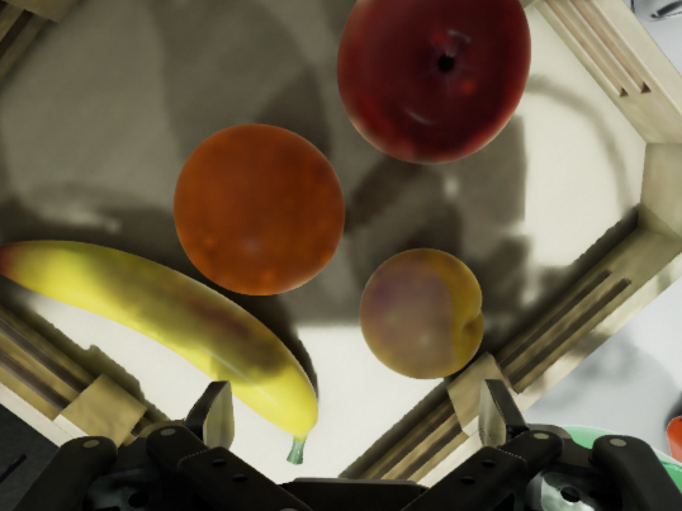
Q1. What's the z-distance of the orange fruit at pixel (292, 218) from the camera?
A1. 22.5 cm

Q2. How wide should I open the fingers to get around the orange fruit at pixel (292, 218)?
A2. 6.9 cm

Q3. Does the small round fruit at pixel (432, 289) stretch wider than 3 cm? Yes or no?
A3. yes

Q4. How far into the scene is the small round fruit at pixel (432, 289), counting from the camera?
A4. 25.2 cm

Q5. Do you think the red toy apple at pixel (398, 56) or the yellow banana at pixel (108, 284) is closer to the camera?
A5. the red toy apple

